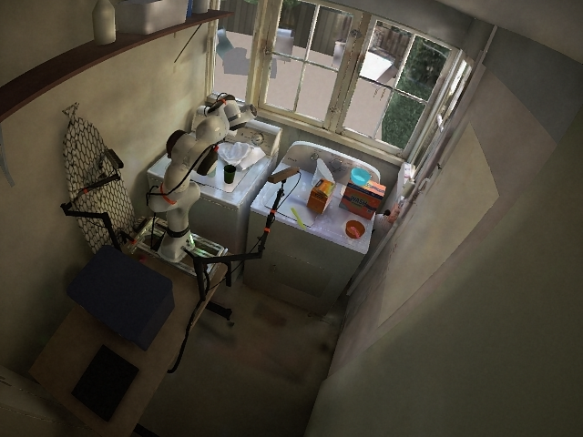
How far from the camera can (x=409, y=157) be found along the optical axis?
6.725 feet

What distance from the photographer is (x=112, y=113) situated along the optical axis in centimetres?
133.0

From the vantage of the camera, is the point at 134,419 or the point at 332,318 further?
the point at 332,318

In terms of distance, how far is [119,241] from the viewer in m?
1.727

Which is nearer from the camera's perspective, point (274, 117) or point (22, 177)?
point (22, 177)

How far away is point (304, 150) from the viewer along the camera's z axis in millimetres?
2010

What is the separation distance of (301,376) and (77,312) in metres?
1.542

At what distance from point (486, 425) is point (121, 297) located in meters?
1.312

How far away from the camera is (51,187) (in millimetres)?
1089

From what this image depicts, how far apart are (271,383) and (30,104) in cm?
214.8

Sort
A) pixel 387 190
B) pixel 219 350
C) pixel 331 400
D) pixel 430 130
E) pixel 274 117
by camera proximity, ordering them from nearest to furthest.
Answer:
pixel 331 400, pixel 430 130, pixel 219 350, pixel 274 117, pixel 387 190

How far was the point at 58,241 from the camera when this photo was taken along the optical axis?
1236mm

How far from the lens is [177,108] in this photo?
1925 millimetres

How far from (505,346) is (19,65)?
66.52 inches

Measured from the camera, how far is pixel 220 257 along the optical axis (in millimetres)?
1180

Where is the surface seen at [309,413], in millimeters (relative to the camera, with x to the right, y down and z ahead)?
(124, 1363, 1766)

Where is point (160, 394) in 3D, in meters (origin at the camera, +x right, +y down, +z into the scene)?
(-0.894, 1.205, 1.652)

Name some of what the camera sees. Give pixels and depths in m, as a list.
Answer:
- detergent box [362,196]: 1.733 m
- black rectangular slab [109,371]: 1.023 m
- white cloth [245,156]: 1.936 m
